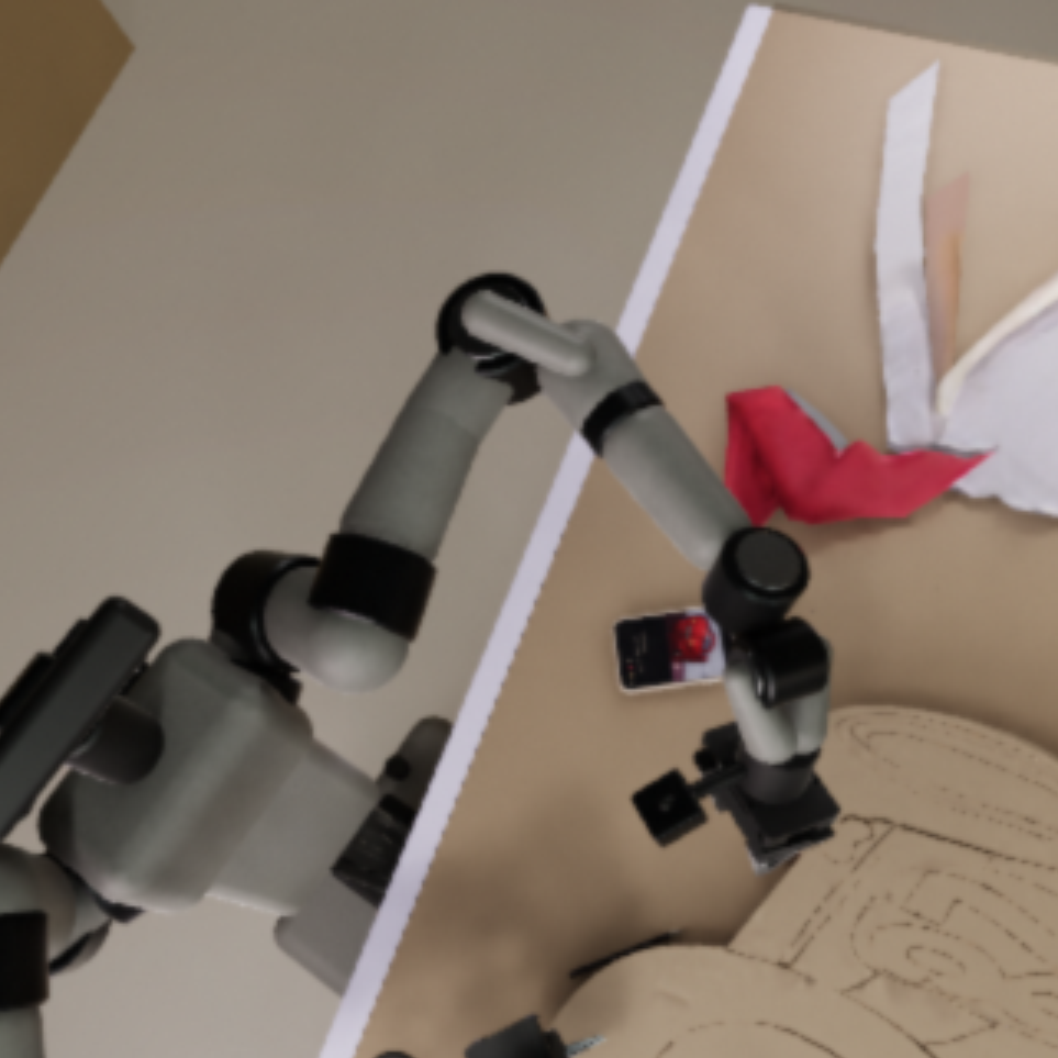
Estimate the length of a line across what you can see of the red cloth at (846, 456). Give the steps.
Real size ≈ 26.5 cm
Edges: (725, 456), (988, 456)
Apparent size = 988 − 725 = 263 px
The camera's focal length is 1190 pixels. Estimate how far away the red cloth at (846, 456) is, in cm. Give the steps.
Distance = focal length × real size ÷ apparent size = 1190 × 26.5 ÷ 263 = 119.9 cm
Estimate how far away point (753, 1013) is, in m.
1.050
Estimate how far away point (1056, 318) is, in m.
1.264
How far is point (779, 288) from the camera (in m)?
1.340
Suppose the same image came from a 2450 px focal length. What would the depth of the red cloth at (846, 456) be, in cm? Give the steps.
Distance = focal length × real size ÷ apparent size = 2450 × 26.5 ÷ 263 = 246.9 cm
